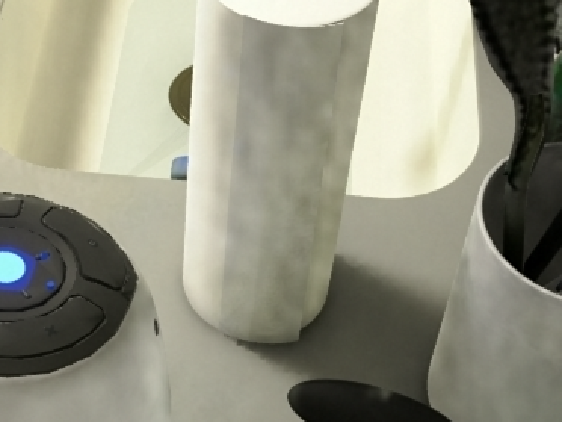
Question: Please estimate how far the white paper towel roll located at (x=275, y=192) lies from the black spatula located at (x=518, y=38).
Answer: Approx. 16.7 cm.

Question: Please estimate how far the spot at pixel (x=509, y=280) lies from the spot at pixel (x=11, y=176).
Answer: Approx. 41.8 cm.

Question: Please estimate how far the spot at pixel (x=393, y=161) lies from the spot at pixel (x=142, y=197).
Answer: Approx. 37.1 cm.

